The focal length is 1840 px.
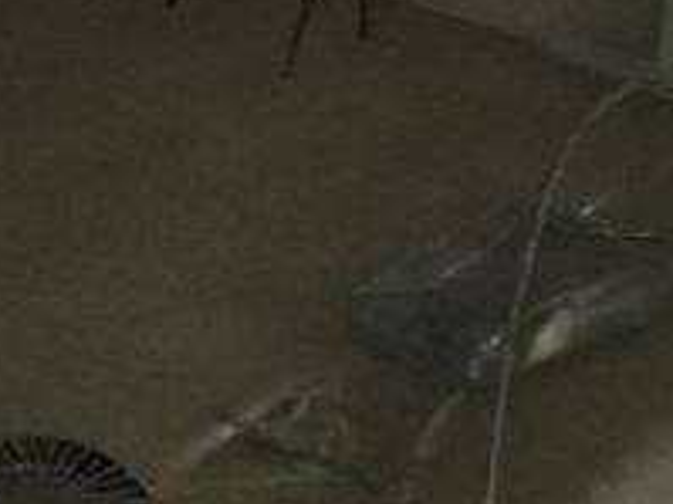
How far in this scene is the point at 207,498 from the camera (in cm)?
163.9

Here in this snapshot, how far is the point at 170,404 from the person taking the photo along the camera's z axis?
1773mm

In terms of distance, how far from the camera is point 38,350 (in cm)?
185.5

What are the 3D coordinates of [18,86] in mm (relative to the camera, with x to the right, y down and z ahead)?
(-422, -220, 2437)

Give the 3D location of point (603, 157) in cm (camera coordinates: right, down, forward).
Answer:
(32.9, -11.6, 228.6)

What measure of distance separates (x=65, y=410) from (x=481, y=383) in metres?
0.41

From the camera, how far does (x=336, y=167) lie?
88.33 inches

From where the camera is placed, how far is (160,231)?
2086 mm

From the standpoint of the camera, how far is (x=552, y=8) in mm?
2575

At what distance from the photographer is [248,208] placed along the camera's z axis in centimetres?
214.3

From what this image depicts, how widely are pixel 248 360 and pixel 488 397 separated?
0.804ft

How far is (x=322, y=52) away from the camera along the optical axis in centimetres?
256.2

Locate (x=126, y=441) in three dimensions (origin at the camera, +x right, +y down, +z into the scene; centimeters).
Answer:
(-19.7, 17.8, 171.5)

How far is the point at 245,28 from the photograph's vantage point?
8.638 feet
